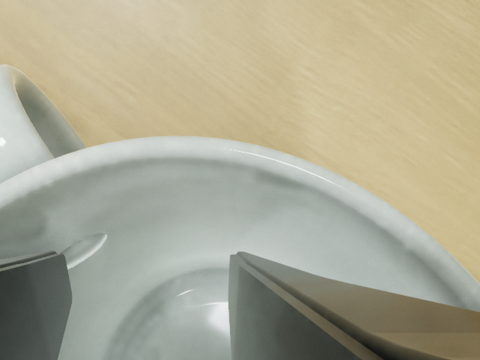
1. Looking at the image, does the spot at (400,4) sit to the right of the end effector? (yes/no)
yes
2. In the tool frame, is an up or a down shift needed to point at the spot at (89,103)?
In the gripper's frame, the vertical direction toward the spot at (89,103) is down.
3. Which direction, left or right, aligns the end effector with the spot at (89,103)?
The lateral correction needed for the spot at (89,103) is to the left.
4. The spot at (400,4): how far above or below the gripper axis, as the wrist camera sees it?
The up/down move of the end effector in its own frame that lines it up with the spot at (400,4) is 1.1 cm up.
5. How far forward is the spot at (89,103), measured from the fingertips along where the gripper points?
Along the gripper's pointing direction, the spot at (89,103) lies ahead of the fingertips by 9.1 cm.
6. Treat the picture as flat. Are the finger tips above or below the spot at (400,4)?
The finger tips appear below the spot at (400,4) in the picture.
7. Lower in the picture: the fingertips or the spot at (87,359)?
The spot at (87,359) is lower in the picture.
